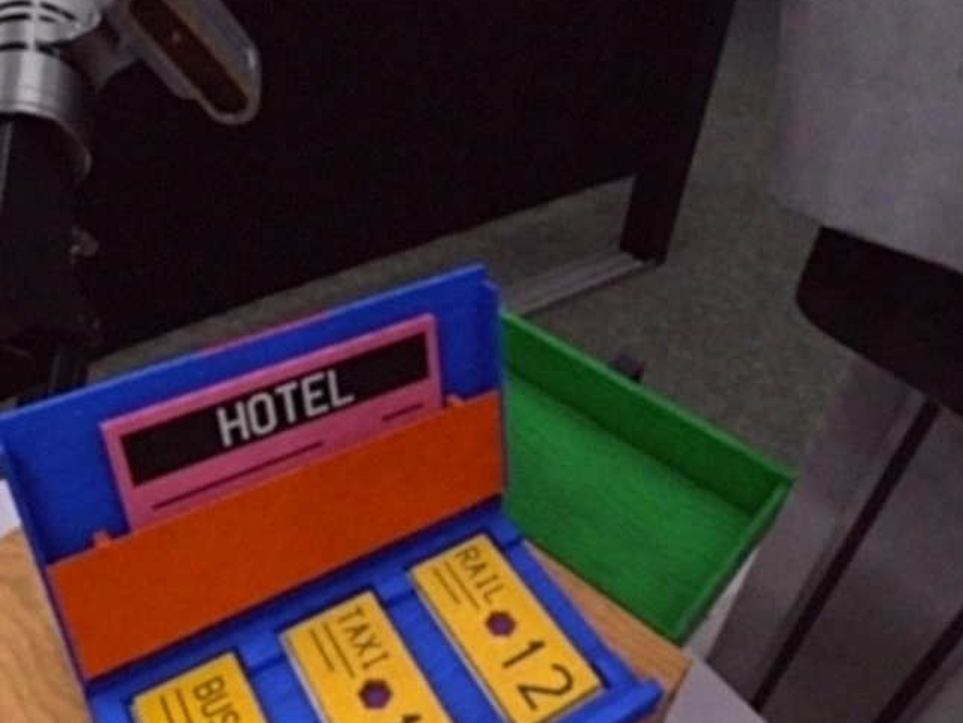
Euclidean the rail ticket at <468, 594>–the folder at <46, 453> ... 16.7 cm.
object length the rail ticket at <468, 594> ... 7.6 cm.
